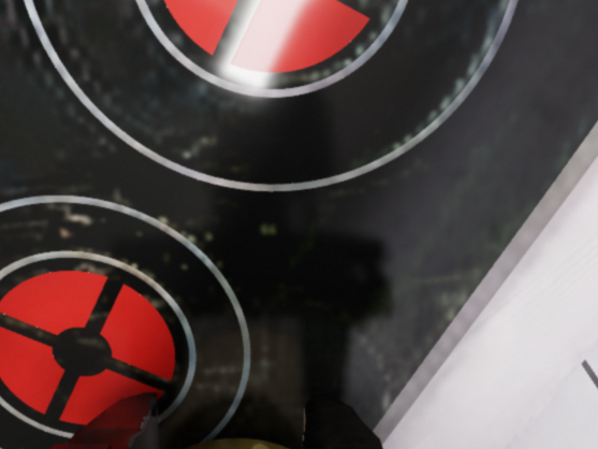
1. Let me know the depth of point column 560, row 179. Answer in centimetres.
15.3
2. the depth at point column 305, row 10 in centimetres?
13.6
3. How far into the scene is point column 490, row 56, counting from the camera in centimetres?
14.1
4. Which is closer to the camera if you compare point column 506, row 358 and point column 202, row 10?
point column 202, row 10
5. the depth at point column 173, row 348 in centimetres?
17.3
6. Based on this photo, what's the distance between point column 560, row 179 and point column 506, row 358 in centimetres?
5.7
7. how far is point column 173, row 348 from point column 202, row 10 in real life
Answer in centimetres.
8.9
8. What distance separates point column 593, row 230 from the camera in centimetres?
16.7
